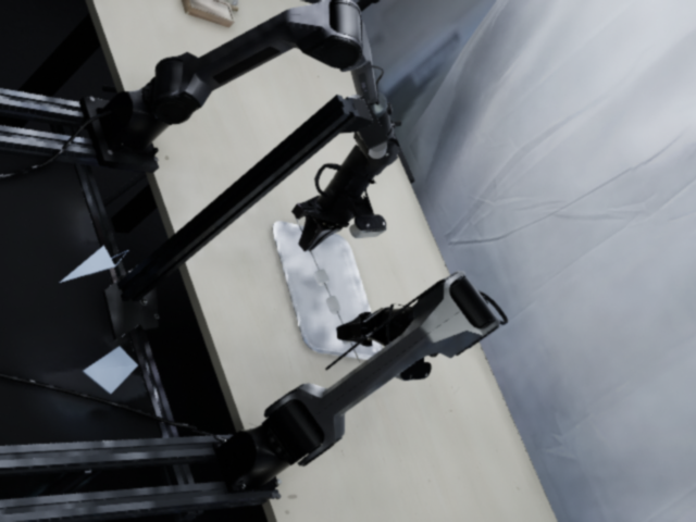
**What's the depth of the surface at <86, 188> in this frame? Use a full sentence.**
Looking through the camera, the surface at <86, 188> is about 6.9 feet away.

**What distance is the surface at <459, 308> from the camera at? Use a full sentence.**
From the viewpoint of this photo, the surface at <459, 308> is 6.1 feet away.

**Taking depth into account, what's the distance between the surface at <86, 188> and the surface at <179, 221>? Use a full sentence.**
The straight-line distance between the surface at <86, 188> and the surface at <179, 221> is 0.5 feet.

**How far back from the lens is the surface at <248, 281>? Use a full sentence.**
The depth at the surface at <248, 281> is 7.3 feet.

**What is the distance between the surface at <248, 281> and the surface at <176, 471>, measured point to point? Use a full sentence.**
The surface at <248, 281> and the surface at <176, 471> are 1.4 feet apart.

